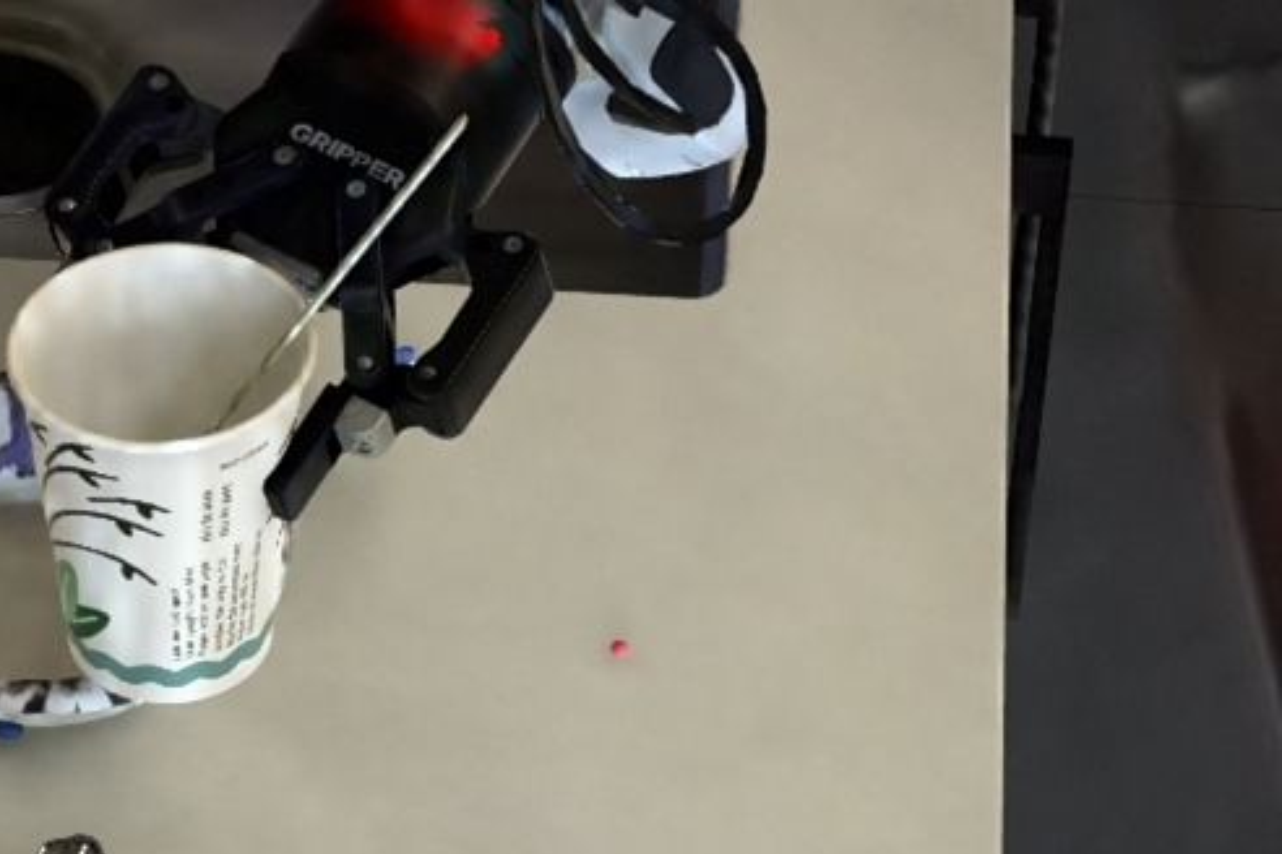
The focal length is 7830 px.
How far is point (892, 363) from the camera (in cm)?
247.9
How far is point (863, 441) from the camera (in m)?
2.453
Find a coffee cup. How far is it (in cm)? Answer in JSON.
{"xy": [152, 568], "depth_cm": 223.1}
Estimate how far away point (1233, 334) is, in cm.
380.6
